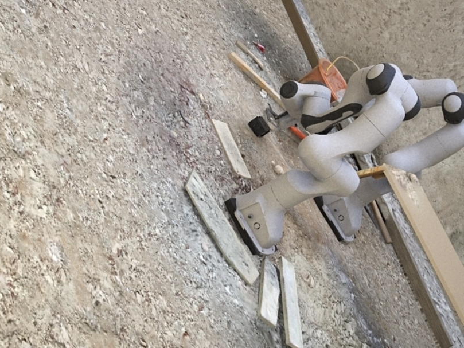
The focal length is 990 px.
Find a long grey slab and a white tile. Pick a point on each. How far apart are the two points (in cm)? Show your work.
Long grey slab: at (211, 221), depth ≈ 308.0 cm
White tile: at (235, 153), depth ≈ 355.5 cm
Gap in the image plane ≈ 22.7 cm
Depth gap = 355.5 - 308.0 = 47.5 cm
Total distance = √(gap in the image plane² + depth gap²) = √(22.7² + 47.5²) = 52.6 cm
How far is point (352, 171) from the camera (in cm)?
318.2
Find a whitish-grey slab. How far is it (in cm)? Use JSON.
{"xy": [268, 306], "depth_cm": 305.1}
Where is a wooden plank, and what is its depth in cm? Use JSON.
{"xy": [447, 277], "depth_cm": 333.5}
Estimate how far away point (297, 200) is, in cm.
321.6
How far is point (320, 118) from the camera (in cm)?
346.6
